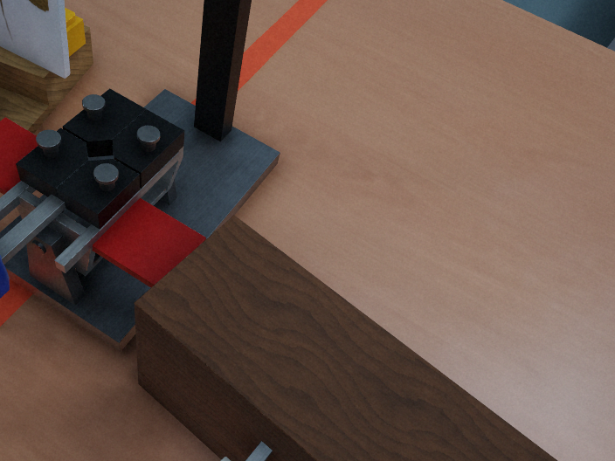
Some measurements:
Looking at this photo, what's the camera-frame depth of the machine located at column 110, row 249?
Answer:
approximately 0.269 metres
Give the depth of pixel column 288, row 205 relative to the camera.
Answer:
approximately 0.392 metres
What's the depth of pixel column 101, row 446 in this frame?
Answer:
approximately 0.281 metres
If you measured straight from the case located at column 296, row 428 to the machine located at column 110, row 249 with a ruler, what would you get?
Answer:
approximately 0.120 metres
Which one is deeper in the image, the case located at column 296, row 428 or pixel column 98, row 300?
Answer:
pixel column 98, row 300
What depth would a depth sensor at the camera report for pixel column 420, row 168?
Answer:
approximately 0.438 metres
